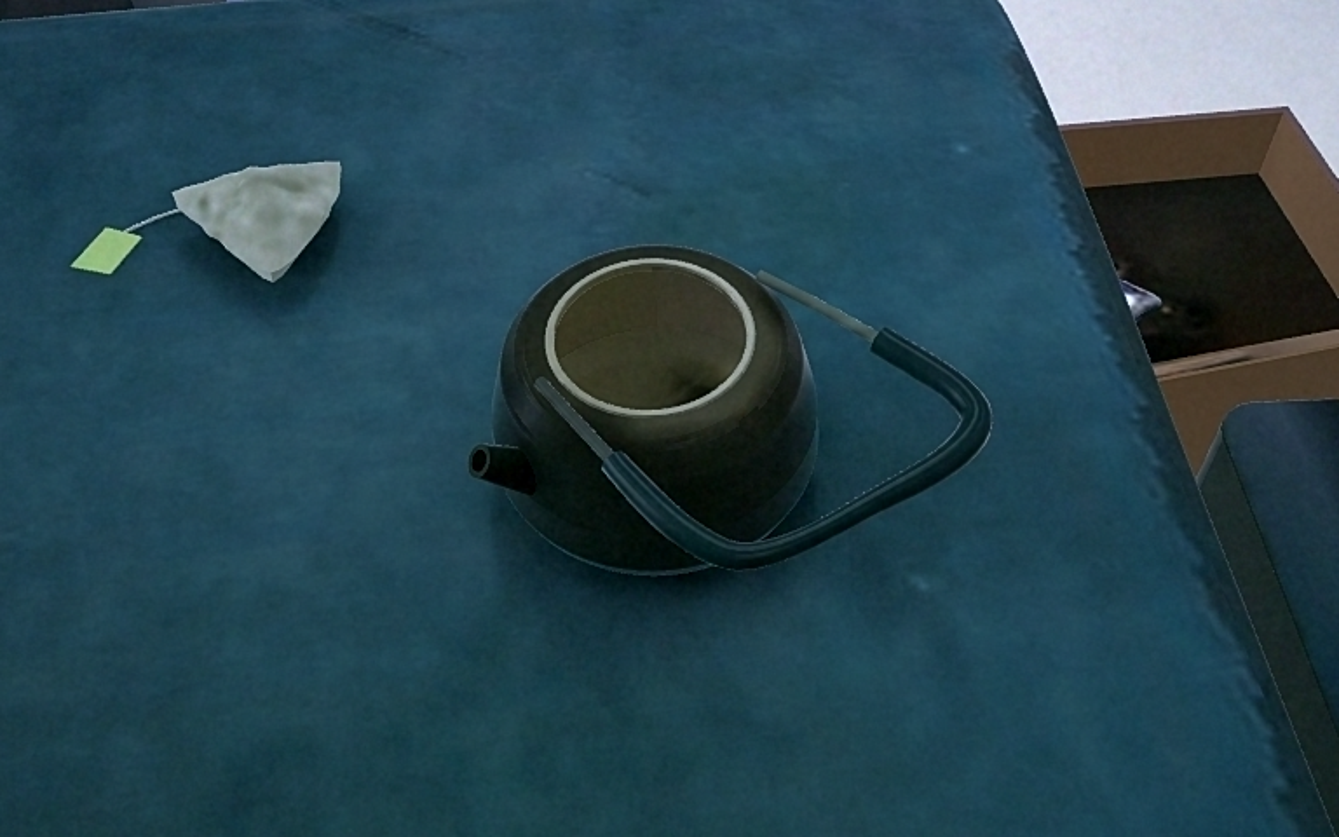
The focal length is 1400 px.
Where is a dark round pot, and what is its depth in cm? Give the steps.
Pixel: (706, 454)
Opposite edges: (500, 358), (914, 496)
Size in the image = sqrt((914 - 500)**2 + (496 - 358)**2) = 436 px
Real size ~ 11.5 cm
Depth = focal length * real size / size in the image = 1400 * 11.5 / 436 = 36.9 cm
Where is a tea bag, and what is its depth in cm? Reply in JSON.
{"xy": [302, 194], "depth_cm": 46.1}
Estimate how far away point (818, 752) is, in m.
0.356
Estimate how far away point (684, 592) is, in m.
0.386
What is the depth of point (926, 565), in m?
0.389
